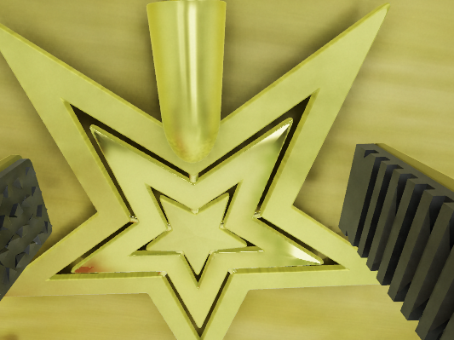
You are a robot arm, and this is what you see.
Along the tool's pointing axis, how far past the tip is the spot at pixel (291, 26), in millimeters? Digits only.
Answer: 22
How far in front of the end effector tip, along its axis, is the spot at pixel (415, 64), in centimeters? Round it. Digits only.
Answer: 2
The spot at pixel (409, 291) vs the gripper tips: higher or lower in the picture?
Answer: lower
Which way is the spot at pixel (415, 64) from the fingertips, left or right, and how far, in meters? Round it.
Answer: 0.06 to the right
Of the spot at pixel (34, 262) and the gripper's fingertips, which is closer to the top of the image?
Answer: the gripper's fingertips
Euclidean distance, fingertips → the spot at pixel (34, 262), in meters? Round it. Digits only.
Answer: 0.07
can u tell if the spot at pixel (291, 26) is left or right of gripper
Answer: right
